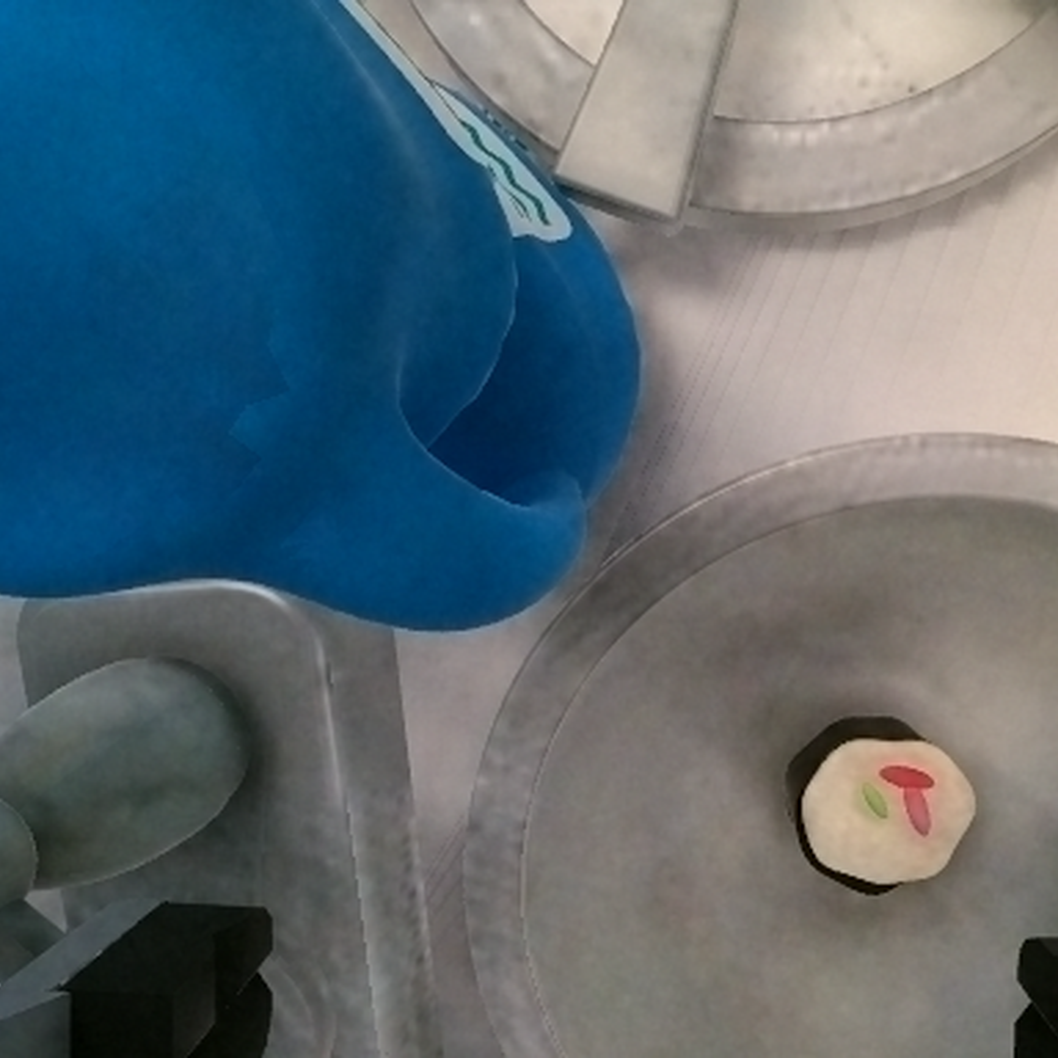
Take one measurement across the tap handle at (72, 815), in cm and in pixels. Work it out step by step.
Real size ≈ 2.4 cm
Opposite edges: (4, 730), (118, 873)
Size in the image = √((118 − 4)² + (873 − 730)²) = 183 px
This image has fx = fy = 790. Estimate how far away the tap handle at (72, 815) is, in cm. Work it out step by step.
Distance from the camera = focal length × real size / size in the image = 790 × 2.4 / 183 = 10.4 cm
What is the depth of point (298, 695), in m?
0.12
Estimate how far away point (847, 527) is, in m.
0.15
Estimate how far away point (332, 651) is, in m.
0.12
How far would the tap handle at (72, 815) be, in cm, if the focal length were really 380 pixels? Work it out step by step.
Distance from the camera = focal length × real size / size in the image = 380 × 2.4 / 183 = 5.0 cm
